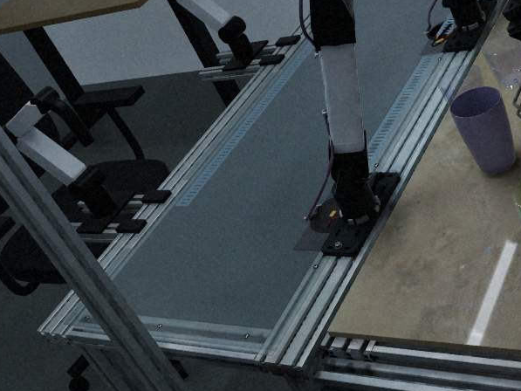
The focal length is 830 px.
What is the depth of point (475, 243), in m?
1.249
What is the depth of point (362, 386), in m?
1.155
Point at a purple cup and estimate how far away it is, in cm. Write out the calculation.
Position in the image: (483, 103)
Edges: (471, 89), (498, 172)
Size in pixels = sqrt((498 - 471)^2 + (172 - 89)^2) = 87 px
Real size ≈ 14.5 cm
Distance = focal length * real size / size in pixels = 830 * 14.5 / 87 = 138.3 cm
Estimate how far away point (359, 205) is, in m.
1.376
